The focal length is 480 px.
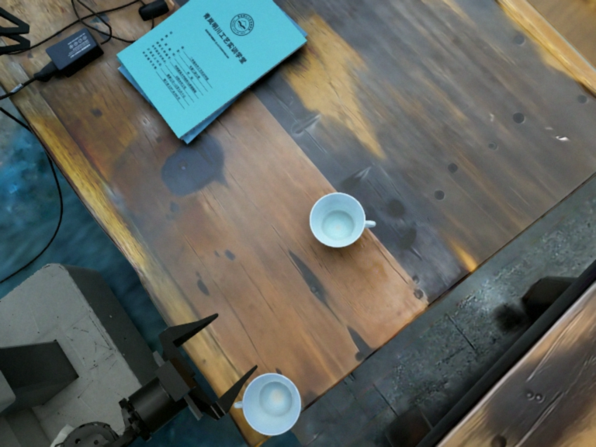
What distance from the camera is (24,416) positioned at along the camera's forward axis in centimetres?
123.3

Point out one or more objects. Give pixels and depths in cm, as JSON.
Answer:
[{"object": "white cup", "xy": [343, 219], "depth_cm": 83.2}, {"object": "charger cord", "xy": [154, 9], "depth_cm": 93.3}, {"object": "teal booklet", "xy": [179, 64], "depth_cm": 89.6}, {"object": "black laptop charger brick", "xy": [69, 50], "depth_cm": 91.7}]

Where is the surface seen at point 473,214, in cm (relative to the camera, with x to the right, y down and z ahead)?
(29.7, -1.5, 81.6)

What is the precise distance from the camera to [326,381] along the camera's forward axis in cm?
78.9

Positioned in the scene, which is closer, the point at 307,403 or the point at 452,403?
the point at 307,403

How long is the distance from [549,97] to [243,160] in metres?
0.54

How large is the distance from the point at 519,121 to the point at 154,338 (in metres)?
1.21

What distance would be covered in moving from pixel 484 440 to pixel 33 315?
1174 millimetres

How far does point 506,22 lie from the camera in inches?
33.34

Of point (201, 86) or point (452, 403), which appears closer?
point (201, 86)

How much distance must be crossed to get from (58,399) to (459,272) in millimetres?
1083

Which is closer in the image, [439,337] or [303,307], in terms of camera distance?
[303,307]

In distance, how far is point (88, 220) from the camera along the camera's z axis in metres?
1.62

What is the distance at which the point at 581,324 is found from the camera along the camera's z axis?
1.05m

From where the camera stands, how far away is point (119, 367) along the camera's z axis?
126.8 cm

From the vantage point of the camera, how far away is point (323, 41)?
0.90 metres

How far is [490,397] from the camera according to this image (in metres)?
1.04

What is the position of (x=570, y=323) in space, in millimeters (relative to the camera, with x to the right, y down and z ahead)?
(593, 219, 1054)
